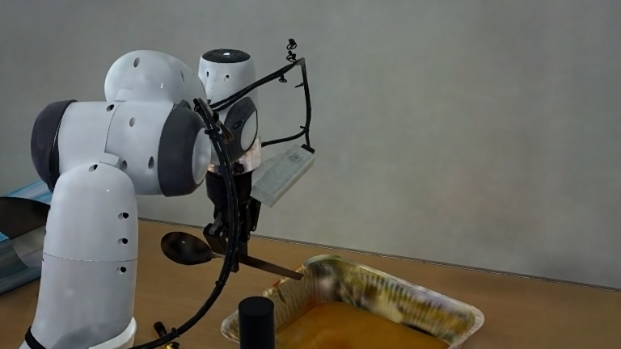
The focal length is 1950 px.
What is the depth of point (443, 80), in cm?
300.3
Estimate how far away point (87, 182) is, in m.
2.23
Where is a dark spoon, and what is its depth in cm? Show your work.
Location: (195, 246)
Edge pixels: (161, 241), (213, 258)
Span in the image = sqrt((213 - 161)^2 + (258 - 241)^2) = 55 px
Actual span: about 8.4 cm
Depth = focal length * actual span / span in the image = 1950 * 8.4 / 55 = 297.8 cm
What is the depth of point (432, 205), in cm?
312.0
